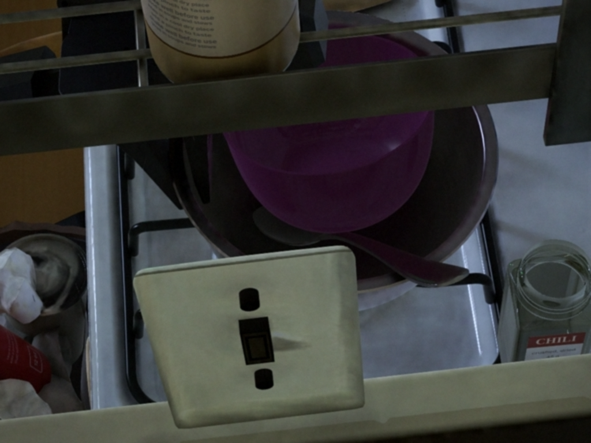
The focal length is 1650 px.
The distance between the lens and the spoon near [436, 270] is 82.8 cm.
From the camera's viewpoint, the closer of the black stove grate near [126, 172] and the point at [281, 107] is the point at [281, 107].
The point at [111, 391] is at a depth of 97.9 cm.
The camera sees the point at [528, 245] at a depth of 101.8 cm.
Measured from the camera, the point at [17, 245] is 137.4 cm away.
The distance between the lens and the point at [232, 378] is 62.4 cm.
